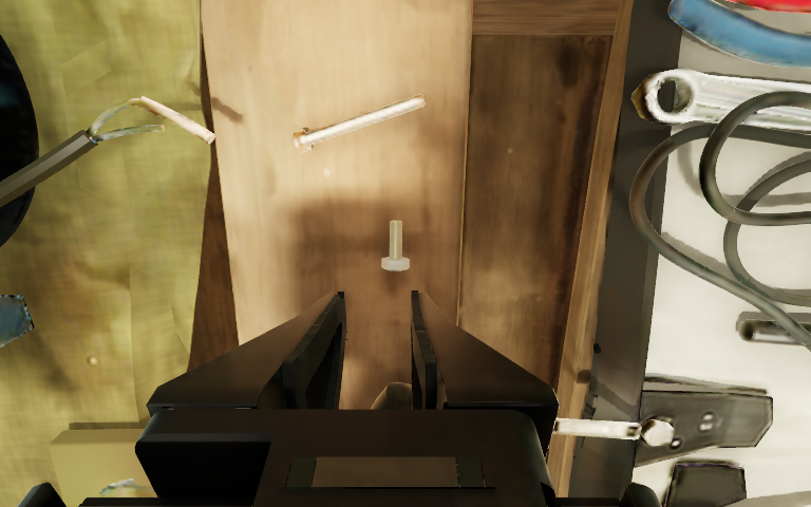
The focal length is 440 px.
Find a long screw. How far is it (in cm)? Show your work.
Pixel: (321, 133)
Opposite edges: (293, 144), (424, 100)
Apparent size = sqrt((424 - 293)^2 + (144 - 100)^2) = 138 px
Actual size ≈ 4.9 cm
Depth = focal length * actual size / apparent size = 440 * 4.9 / 138 = 15.6 cm
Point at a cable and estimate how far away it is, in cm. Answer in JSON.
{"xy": [710, 156], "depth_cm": 13.5}
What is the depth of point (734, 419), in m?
0.179
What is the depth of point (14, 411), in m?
0.193
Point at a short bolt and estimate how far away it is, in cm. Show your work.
Pixel: (394, 265)
Opposite edges: (395, 221), (395, 270)
Apparent size = 270 - 221 = 49 px
Actual size ≈ 1.9 cm
Depth = focal length * actual size / apparent size = 440 * 1.9 / 49 = 17.1 cm
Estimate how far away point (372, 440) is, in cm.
7.3
